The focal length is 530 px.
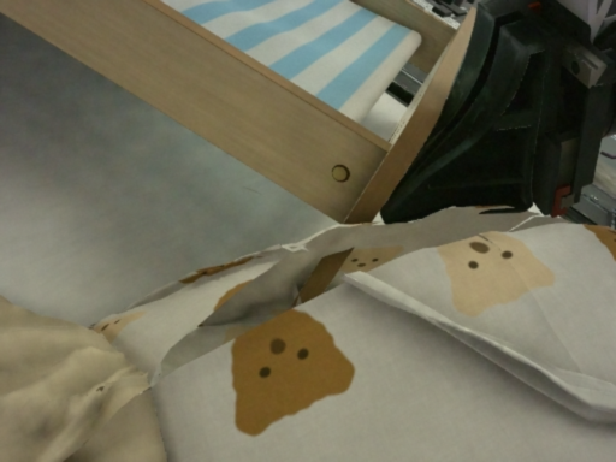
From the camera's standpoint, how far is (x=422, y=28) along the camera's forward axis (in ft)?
1.837

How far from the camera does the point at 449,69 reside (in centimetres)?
32.7

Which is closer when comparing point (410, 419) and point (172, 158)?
point (410, 419)

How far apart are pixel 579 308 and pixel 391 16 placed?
1.505 ft

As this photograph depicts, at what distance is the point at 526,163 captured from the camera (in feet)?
0.875

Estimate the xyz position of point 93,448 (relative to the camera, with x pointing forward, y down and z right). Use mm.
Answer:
(166, 68, -67)

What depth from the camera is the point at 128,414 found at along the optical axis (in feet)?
0.552

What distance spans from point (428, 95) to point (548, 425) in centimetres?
17.3

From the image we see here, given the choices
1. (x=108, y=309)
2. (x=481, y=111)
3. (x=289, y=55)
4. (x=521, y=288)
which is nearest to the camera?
(x=521, y=288)

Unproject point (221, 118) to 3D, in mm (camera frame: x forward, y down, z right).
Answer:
(290, -61, -47)

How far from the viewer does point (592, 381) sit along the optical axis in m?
0.163

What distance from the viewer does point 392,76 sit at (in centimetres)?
43.5

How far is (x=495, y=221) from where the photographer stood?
31.1 cm

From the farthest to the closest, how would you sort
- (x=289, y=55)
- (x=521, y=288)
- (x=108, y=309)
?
1. (x=289, y=55)
2. (x=108, y=309)
3. (x=521, y=288)

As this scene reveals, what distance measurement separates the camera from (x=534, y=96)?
239mm

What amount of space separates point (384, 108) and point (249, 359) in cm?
53.5

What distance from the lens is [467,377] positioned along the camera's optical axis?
161 millimetres

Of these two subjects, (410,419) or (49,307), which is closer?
(410,419)

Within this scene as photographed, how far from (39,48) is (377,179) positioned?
322 millimetres

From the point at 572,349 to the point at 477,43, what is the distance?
15.6cm

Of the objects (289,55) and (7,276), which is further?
(289,55)

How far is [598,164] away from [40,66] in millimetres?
815

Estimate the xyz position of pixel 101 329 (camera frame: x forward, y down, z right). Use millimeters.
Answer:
(236, 43, -91)
